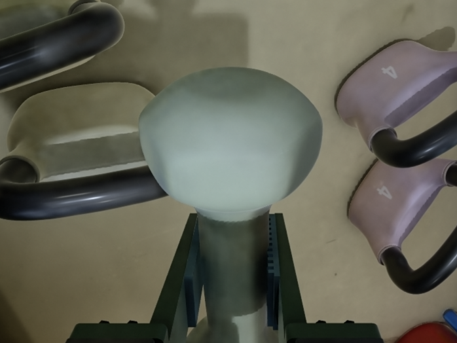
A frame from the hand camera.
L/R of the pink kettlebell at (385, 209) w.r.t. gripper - right
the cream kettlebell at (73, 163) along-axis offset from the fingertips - 18.3 cm
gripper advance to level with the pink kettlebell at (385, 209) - 33.4 cm
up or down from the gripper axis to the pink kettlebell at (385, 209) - down
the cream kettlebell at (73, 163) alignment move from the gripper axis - left by 14.0 cm; down by 3.8 cm
